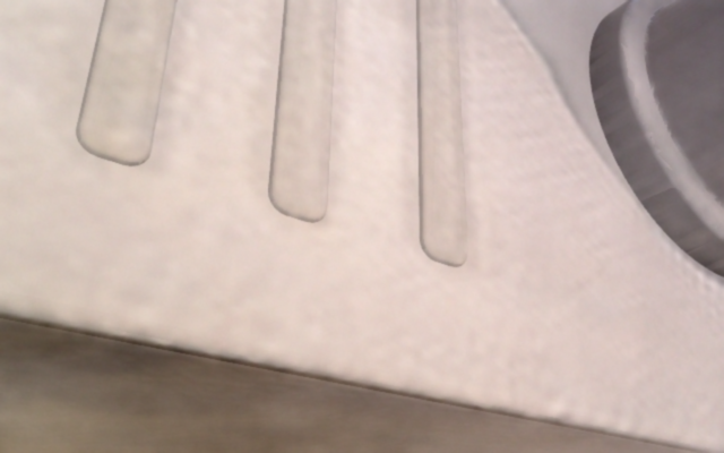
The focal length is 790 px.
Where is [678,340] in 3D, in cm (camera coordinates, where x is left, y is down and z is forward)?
(-4.2, 1.5, 10.5)

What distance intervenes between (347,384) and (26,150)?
35 mm

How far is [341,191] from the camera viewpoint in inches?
3.21

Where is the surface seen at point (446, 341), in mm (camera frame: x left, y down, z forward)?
(-9, 12, 82)

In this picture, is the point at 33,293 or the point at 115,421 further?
the point at 115,421

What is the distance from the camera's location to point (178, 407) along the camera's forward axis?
0.279 feet

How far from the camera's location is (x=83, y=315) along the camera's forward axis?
0.204 ft

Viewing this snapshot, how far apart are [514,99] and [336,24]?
0.028 meters

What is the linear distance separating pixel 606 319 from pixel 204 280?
5.3cm

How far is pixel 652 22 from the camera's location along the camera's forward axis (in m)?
0.118

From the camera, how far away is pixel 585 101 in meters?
0.114

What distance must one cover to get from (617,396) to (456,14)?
0.171 feet

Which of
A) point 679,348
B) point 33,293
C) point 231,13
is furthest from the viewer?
point 679,348

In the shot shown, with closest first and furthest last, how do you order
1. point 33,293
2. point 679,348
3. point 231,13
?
1. point 33,293
2. point 231,13
3. point 679,348

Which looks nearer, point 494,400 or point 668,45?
point 494,400

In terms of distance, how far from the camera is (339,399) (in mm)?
81

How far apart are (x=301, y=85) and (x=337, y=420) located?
38mm

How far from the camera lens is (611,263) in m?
0.103

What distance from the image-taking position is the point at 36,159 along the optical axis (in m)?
0.065

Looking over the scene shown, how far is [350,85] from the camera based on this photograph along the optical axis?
88mm

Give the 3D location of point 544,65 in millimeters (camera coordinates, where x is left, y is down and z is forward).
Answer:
(-26, -23, 111)
